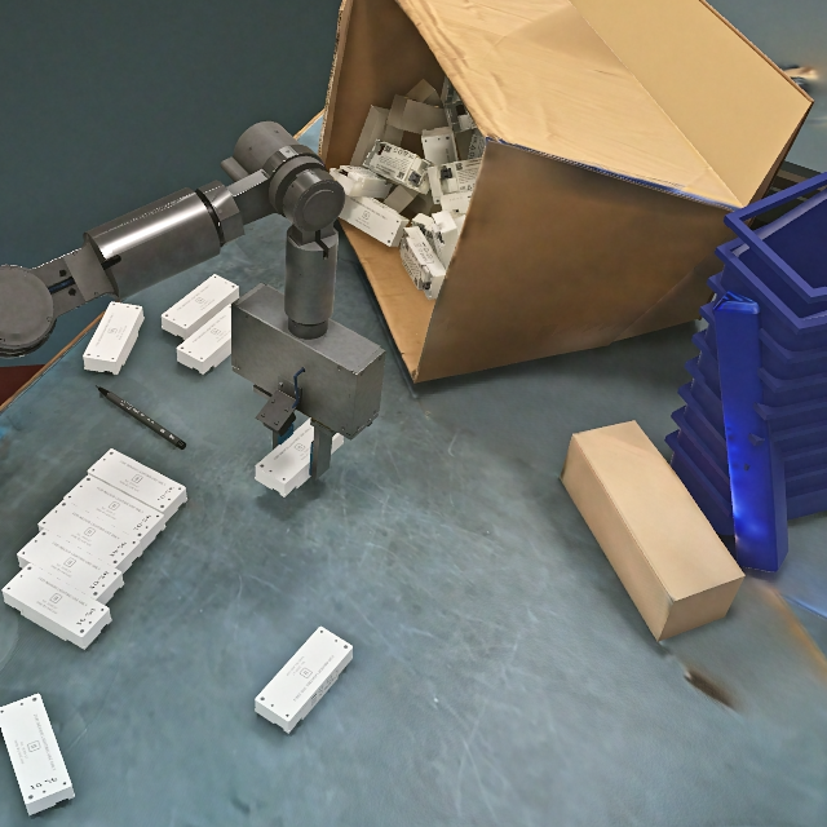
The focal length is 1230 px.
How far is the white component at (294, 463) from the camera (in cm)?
123.0
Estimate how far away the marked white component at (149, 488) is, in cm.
129.7
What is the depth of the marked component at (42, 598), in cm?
117.0
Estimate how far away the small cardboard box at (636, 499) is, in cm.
121.4
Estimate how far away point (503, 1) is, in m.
1.354
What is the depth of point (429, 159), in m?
1.491
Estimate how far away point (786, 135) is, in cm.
120.9
